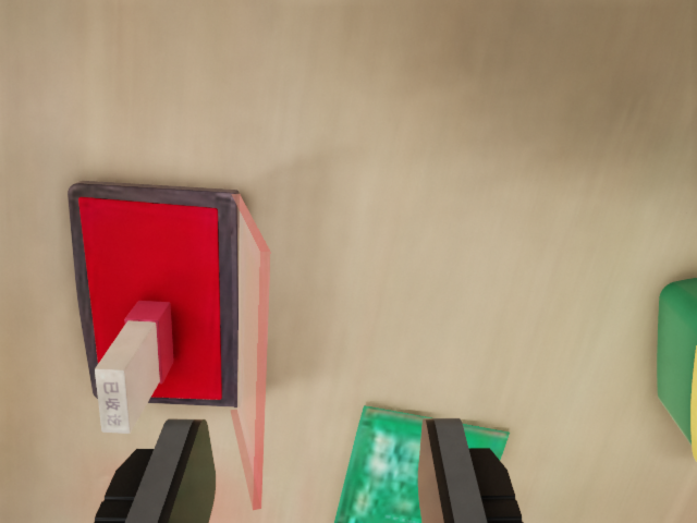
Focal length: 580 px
**Question:** For my depth test, please say which of the stamp located at (x=118, y=379) and the spot at pixel (x=340, y=354) is the farther object.
**Answer:** spot at pixel (x=340, y=354)

**Question:** Judge whether the spot at pixel (x=350, y=356) lies more than 16 in away from the camera. Answer yes or no.
**Answer:** No.

**Question:** hey which is further back, the spot at pixel (x=12, y=77) or the spot at pixel (x=391, y=471)
**Answer:** spot at pixel (x=391, y=471)

**Question:** How far into the scene is the spot at pixel (x=442, y=457), counting from the camera, in inches? A rough figure will do. Number only.
**Answer:** 4

**Question:** Could you estimate how far the spot at pixel (x=206, y=458) is from the camera, in inches? A rough figure will do. Number only.
**Answer:** 4

